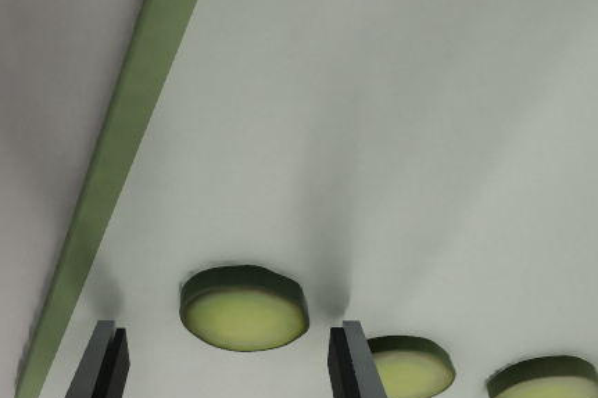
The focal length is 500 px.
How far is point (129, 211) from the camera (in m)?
0.10
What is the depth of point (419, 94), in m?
0.09
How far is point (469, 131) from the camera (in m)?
0.09
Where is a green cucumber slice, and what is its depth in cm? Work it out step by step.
Position in the image: (231, 303)
Endpoints: (178, 308), (308, 308)
Apparent span = 308 - 178 = 130 px
Physical span ~ 3.0 cm
Distance = focal length * physical span / apparent span = 500 * 3.0 / 130 = 11.5 cm
